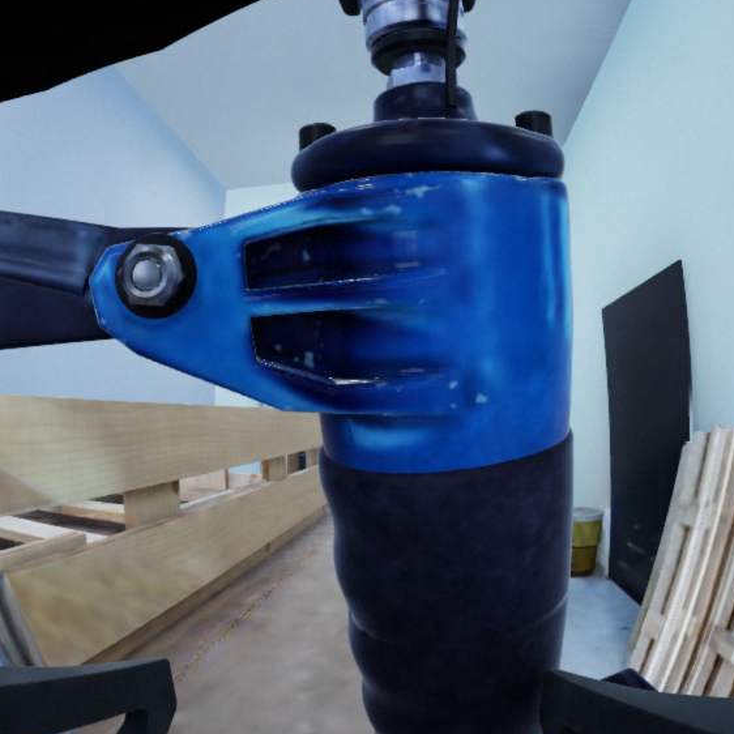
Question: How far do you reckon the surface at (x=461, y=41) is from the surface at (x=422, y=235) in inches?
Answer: 2.0 inches.

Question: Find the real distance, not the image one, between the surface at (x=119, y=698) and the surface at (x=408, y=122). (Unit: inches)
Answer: 4.5 inches.

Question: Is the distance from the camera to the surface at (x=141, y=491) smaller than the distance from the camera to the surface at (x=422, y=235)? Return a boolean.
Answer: False

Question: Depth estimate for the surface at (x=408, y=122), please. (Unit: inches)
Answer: 2.8 inches.

